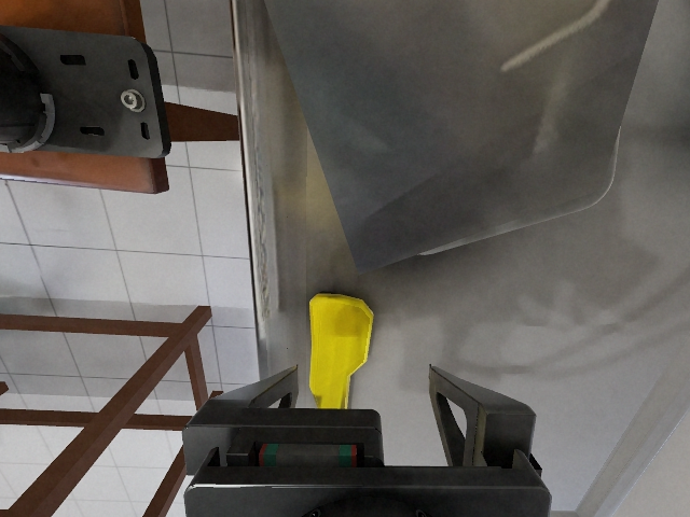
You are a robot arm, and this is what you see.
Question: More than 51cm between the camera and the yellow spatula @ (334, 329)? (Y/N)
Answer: N.

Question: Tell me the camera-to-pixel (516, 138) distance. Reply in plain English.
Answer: Around 11.8cm.

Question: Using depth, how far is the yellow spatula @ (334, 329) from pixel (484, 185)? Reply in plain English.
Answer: Straight line: 14.5cm.

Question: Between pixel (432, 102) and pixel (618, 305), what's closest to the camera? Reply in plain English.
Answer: Pixel (432, 102) is nearer.

